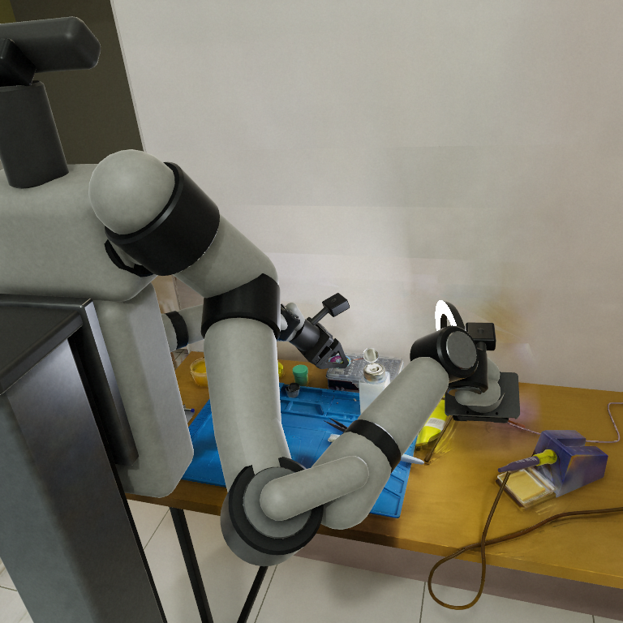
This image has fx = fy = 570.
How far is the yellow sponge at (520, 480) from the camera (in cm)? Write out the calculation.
Physical size ≈ 5.2 cm
Opposite edges: (513, 473), (535, 495)
Apparent size = √((535 − 513)² + (495 − 473)²) = 31 px
Distance from the camera = focal length × physical size ÷ apparent size = 570 × 5.2 ÷ 31 = 95.6 cm
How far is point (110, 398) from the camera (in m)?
0.640
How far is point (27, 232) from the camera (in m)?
0.585
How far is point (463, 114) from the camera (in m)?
1.013
